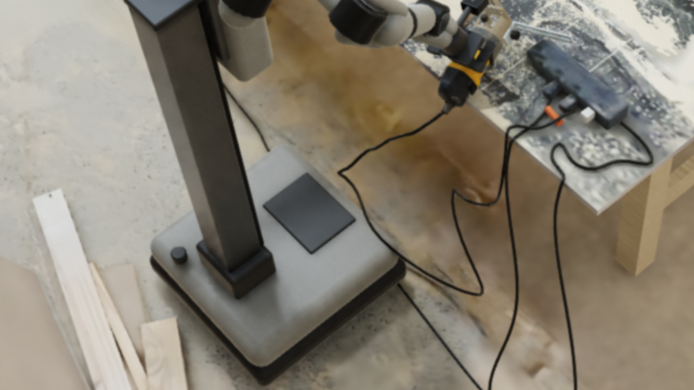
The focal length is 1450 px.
Operator: quick q: the fibreboard strip @ (115, 279) farther from cam than the dark power strip @ (593, 90)?
Robot: yes
Operator: Estimate how far from the lens the pale wooden offcut @ (168, 361) is. No need to be exact.
Robot: 3.7m
Operator: Work out how far the spot at pixel (62, 362) is from the camera's viewpoint. No need to be exact.
Robot: 3.7m
Operator: I'd like the distance from the camera to the spot at pixel (144, 263). No need to be exact.
Robot: 3.9m
Operator: Quick one: depth of the spot at pixel (92, 314)? No need to be exact.
Robot: 3.8m
